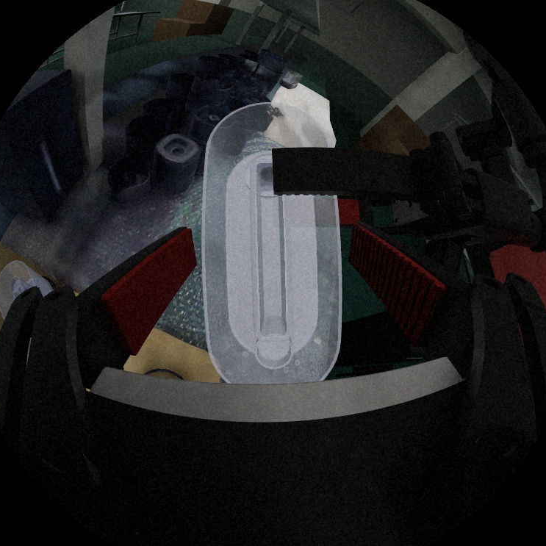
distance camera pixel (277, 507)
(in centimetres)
1.0
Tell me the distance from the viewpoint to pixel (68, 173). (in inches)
9.0
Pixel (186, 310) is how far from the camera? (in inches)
12.2
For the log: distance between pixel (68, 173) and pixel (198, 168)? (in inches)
10.7
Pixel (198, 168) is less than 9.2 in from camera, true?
No
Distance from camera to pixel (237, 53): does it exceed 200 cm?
No
